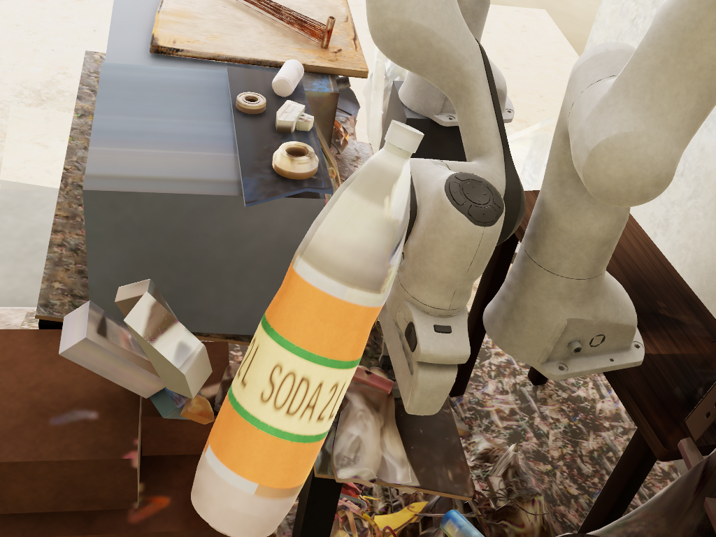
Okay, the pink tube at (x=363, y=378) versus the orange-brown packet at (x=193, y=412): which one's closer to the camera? orange-brown packet
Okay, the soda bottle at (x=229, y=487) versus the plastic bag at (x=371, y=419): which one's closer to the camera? soda bottle
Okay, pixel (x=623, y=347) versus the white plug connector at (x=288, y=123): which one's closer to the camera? white plug connector at (x=288, y=123)
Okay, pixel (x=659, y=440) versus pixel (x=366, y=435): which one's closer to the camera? pixel (x=366, y=435)
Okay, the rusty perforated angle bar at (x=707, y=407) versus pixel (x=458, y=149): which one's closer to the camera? rusty perforated angle bar at (x=707, y=407)
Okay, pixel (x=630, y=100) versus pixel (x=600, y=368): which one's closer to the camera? pixel (x=630, y=100)
